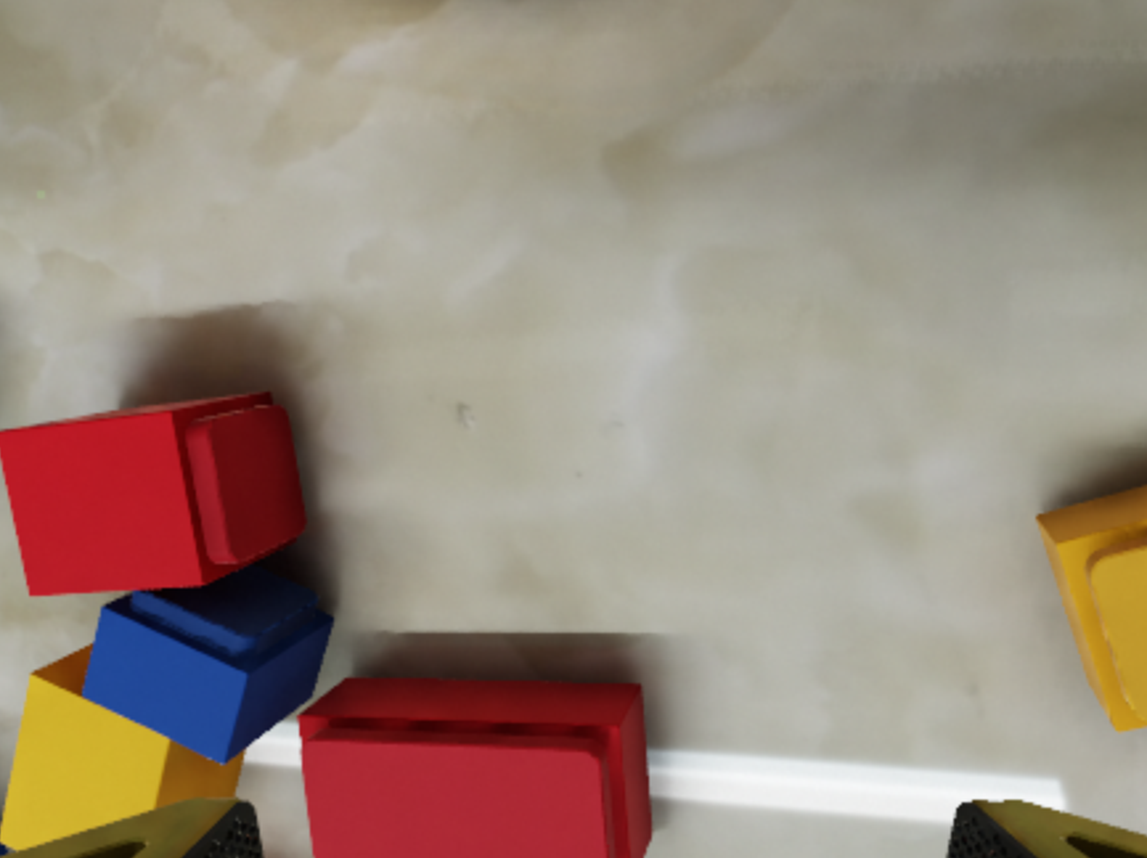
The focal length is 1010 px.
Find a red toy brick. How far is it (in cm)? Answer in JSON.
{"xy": [422, 761], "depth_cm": 18.3}
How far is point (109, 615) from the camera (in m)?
0.186
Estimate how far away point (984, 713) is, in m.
0.181
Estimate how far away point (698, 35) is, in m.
0.175
